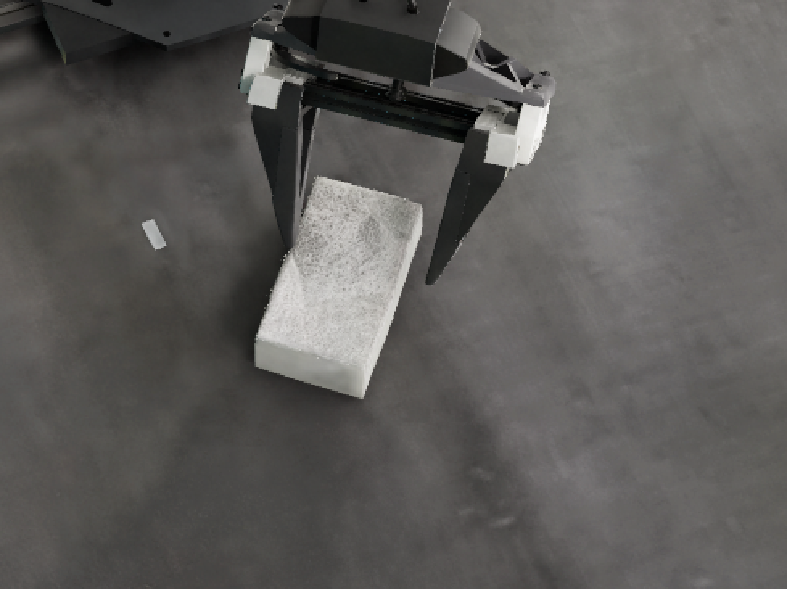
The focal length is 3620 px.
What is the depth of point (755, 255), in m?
1.861
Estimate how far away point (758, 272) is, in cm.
185.5
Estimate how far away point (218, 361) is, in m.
1.824
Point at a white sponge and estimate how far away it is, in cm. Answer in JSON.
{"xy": [361, 292], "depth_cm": 181.3}
